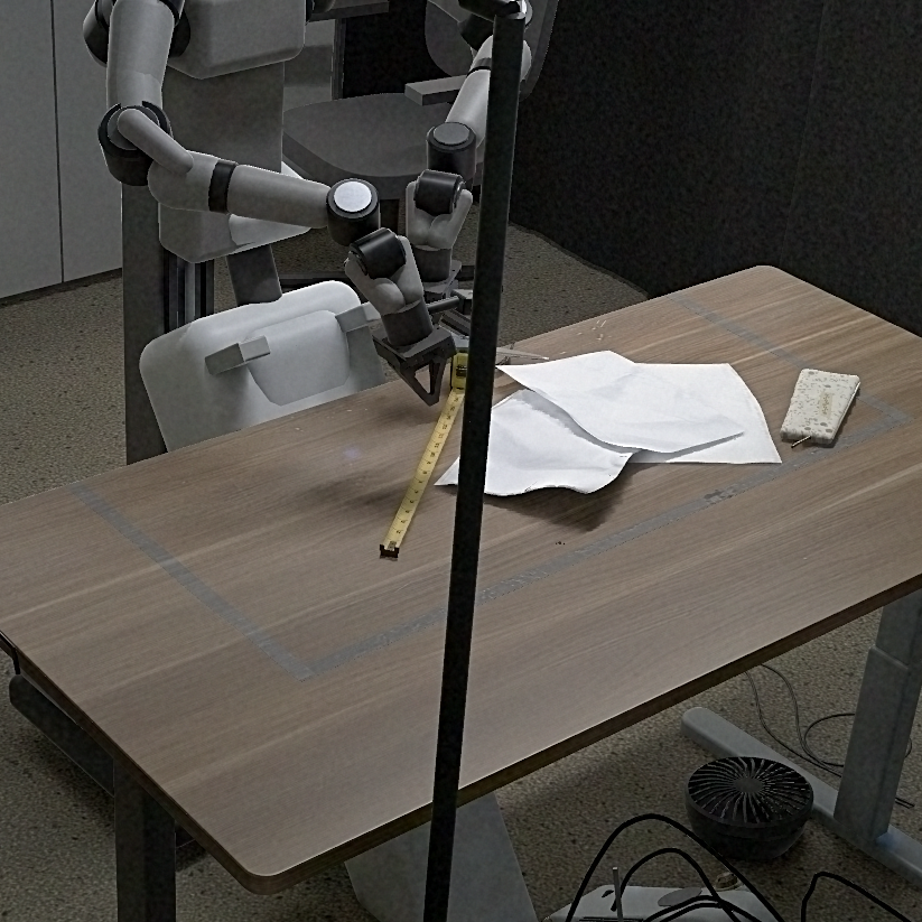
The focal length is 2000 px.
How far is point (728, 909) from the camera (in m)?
2.784
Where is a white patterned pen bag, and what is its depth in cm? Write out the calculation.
Position in the image: (804, 417)
Edge pixels: (791, 399), (843, 418)
Size in pixels = √((843 - 791)² + (418 - 399)²) = 55 px
True size ≈ 7.6 cm
Depth = focal length · true size / size in pixels = 2000 · 7.6 / 55 = 276.4 cm
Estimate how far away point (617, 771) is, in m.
3.410
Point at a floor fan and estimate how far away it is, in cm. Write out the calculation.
Position in the image: (745, 790)
Edge pixels: (684, 808), (813, 808)
Size in pixels = 813 - 684 = 129 px
True size ≈ 20.4 cm
Depth = focal length · true size / size in pixels = 2000 · 20.4 / 129 = 316.3 cm
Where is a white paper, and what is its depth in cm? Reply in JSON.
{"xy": [655, 417], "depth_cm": 267.1}
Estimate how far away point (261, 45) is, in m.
2.705
